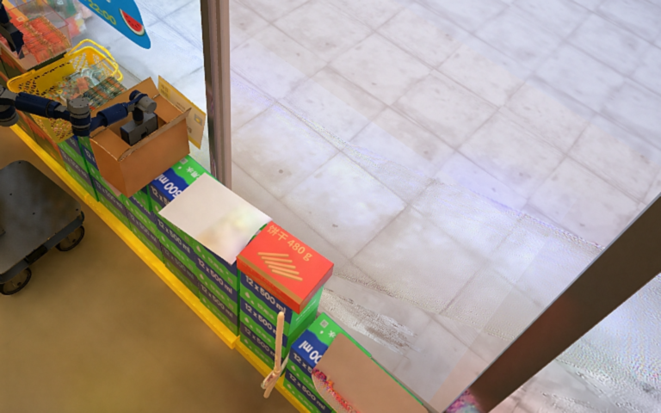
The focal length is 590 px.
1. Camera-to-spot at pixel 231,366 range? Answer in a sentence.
Relative to the camera, the spot at pixel 231,366 sits at a depth of 10.1 ft.
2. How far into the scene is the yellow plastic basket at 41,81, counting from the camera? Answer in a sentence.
The yellow plastic basket at 41,81 appears at a camera distance of 9.6 ft.
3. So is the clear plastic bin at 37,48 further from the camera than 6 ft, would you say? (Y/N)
Y.
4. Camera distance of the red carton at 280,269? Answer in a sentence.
The red carton at 280,269 has a depth from the camera of 7.6 ft.
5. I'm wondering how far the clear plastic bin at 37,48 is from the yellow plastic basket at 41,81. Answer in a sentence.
The direct distance between the yellow plastic basket at 41,81 and the clear plastic bin at 37,48 works out to 0.6 ft.
